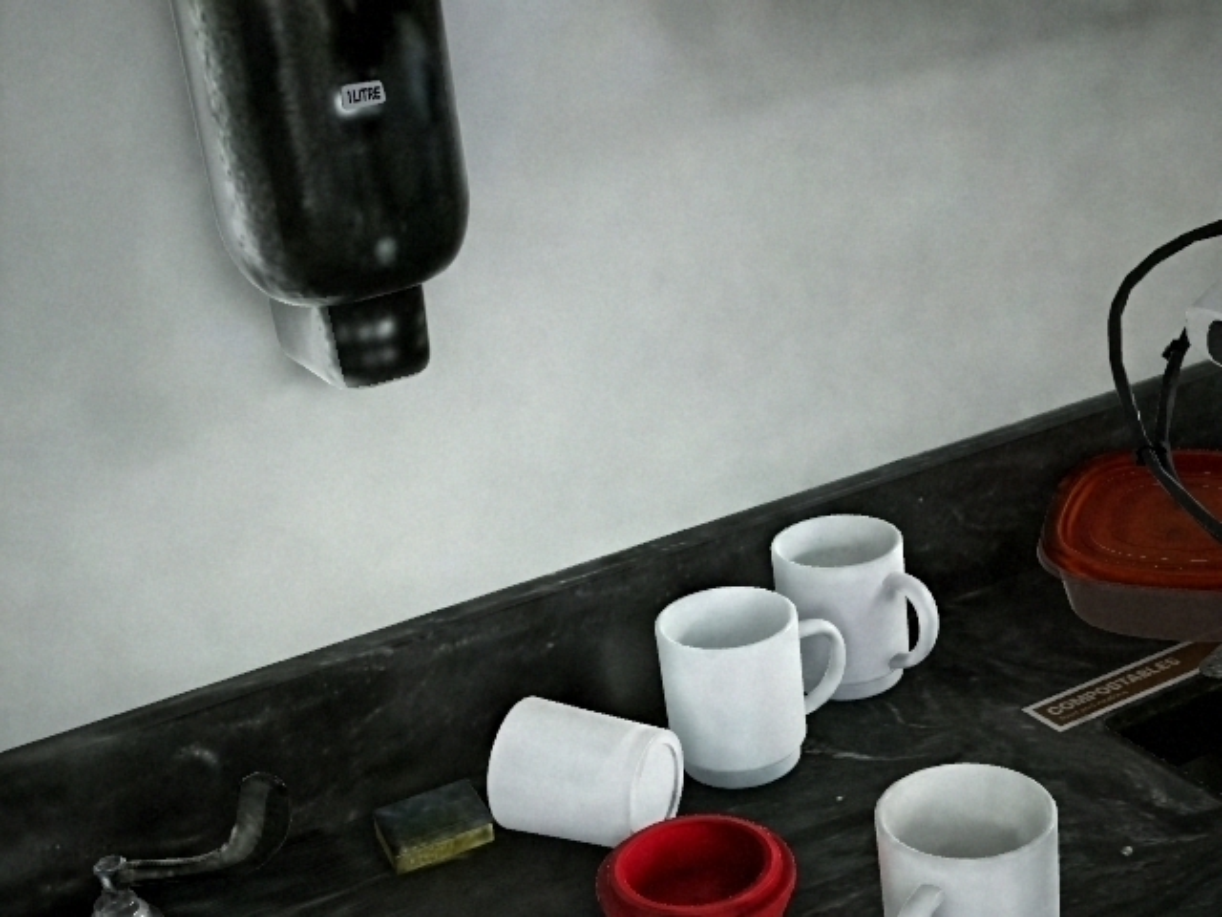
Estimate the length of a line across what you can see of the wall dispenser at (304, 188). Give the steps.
Actual size ~ 12.2 cm
Edges: (211, 203), (467, 163)
Size in the image = sqrt((467 - 211)**2 + (203 - 163)**2) = 259 px
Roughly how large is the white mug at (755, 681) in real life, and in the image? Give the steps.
Actual size ~ 11.1 cm
Edges: (742, 586), (770, 781)
Size in the image = sqrt((770 - 742)**2 + (781 - 586)**2) = 197 px
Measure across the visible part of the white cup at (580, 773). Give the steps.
Actual size ~ 10.6 cm
Edges: (491, 756), (681, 794)
Size in the image = sqrt((681 - 491)**2 + (794 - 756)**2) = 194 px
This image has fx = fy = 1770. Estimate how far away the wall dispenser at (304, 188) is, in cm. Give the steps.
Depth = focal length * actual size / size in the image = 1770 * 12.2 / 259 = 83.4 cm
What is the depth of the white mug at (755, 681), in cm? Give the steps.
Depth = focal length * actual size / size in the image = 1770 * 11.1 / 197 = 99.7 cm
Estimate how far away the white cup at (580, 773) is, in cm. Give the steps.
Depth = focal length * actual size / size in the image = 1770 * 10.6 / 194 = 96.7 cm
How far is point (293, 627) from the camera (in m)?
0.98
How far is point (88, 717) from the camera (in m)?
0.94
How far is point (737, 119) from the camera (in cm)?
102.2
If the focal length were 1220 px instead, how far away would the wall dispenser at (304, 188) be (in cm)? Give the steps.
Depth = focal length * actual size / size in the image = 1220 * 12.2 / 259 = 57.5 cm
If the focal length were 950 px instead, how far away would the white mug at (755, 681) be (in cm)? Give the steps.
Depth = focal length * actual size / size in the image = 950 * 11.1 / 197 = 53.5 cm
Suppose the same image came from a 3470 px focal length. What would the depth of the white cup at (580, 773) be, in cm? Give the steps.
Depth = focal length * actual size / size in the image = 3470 * 10.6 / 194 = 189.6 cm
